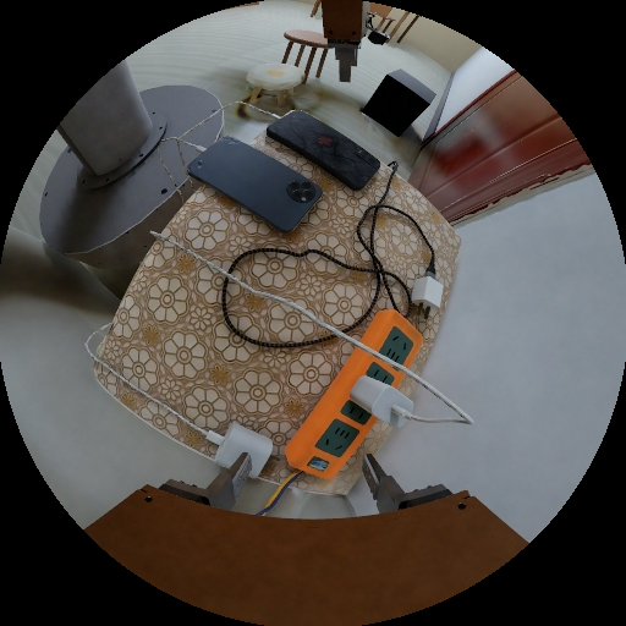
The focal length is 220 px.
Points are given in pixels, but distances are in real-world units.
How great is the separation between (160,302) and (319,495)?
0.931ft

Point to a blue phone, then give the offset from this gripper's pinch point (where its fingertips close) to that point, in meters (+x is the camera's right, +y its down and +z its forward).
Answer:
(254, 169), offset (-0.058, -0.269, 0.057)

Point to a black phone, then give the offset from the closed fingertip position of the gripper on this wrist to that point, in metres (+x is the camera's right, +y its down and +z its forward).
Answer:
(355, 175), offset (0.055, -0.279, 0.085)

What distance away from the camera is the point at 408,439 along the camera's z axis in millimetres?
221

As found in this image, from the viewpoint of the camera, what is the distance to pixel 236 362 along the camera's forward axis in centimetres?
19.1

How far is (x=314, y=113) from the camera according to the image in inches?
29.66

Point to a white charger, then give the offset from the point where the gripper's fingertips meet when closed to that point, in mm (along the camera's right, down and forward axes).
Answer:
[246, 440], offset (-53, -4, 25)

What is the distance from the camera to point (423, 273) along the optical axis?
25.4 cm

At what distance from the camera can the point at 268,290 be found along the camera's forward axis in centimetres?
20.2

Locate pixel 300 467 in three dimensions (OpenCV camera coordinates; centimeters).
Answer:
(-1.2, 14.9, 17.3)

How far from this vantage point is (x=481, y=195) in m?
0.288

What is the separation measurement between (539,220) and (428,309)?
0.223 m

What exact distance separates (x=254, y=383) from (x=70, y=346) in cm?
24.3

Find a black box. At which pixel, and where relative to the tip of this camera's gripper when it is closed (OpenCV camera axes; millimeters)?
[412,97], offset (485, -1156, 462)

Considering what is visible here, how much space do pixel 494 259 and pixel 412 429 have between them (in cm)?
26.1

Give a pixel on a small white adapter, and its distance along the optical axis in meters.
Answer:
(429, 296), 0.220 meters

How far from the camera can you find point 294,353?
206 mm

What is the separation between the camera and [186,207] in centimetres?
18.1

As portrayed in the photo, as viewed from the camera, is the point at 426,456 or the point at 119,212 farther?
the point at 119,212

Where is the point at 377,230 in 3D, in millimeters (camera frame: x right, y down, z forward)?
(76, -98, 238)

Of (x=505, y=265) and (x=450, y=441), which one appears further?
(x=505, y=265)

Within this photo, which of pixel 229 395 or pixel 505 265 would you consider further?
pixel 505 265
